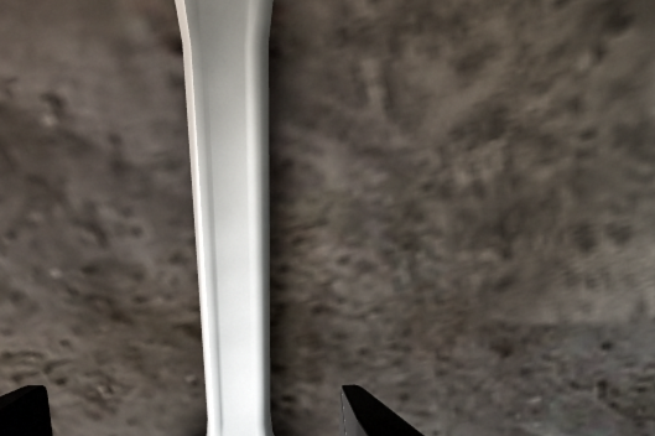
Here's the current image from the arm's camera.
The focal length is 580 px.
forward gap from the gripper tips along the tool axis to the spot at (255, 424) (metres) ... 0.057
the spot at (255, 424) vertical alignment error from the gripper axis, hand camera (metres; count down as positive) ... +0.044
jaws-to-spot at (247, 138) translation (metres; count right and down and forward as positive) ... [+0.007, -0.037, +0.039]
